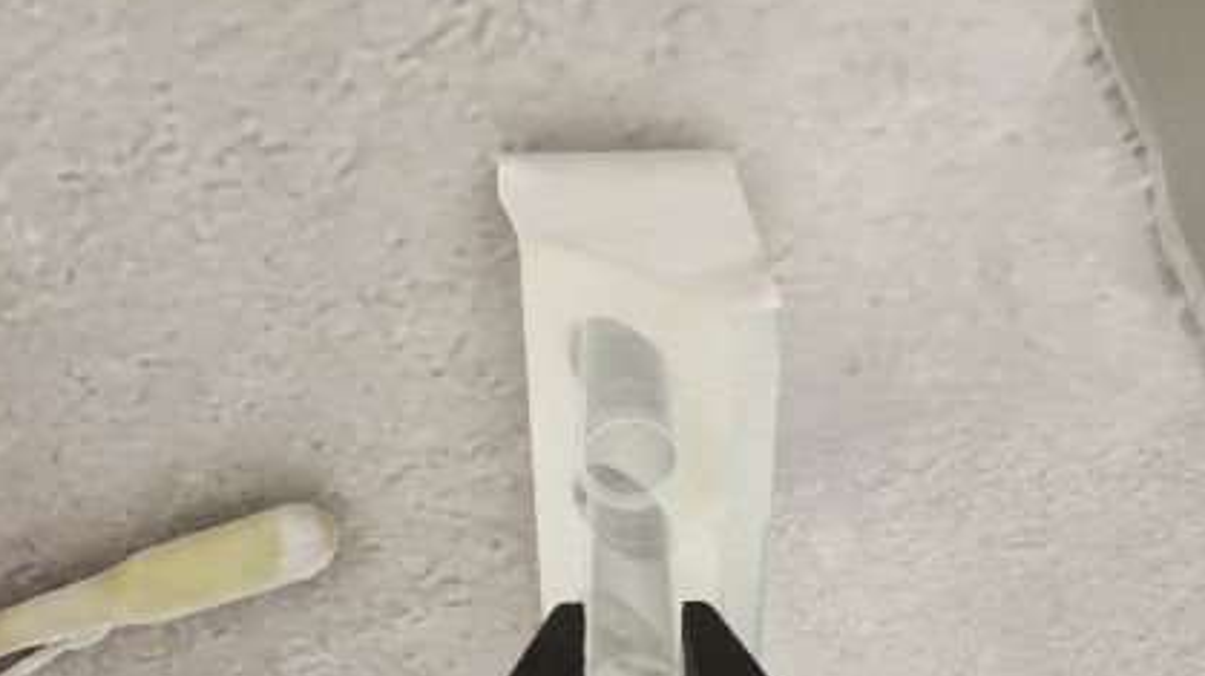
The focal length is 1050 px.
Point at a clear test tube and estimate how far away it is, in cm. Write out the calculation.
Location: (642, 470)
Edges: (575, 412), (681, 412)
Span in pixels = 681 − 575 = 106 px
Real span ≈ 1.1 cm
Depth = focal length × real span / span in pixels = 1050 × 1.1 / 106 = 10.9 cm
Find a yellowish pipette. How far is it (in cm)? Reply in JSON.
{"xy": [237, 571], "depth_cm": 18.6}
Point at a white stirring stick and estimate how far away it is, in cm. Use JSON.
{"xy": [76, 640], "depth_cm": 20.9}
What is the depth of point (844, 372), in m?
0.183
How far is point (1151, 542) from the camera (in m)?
0.199
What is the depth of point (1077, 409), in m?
0.186
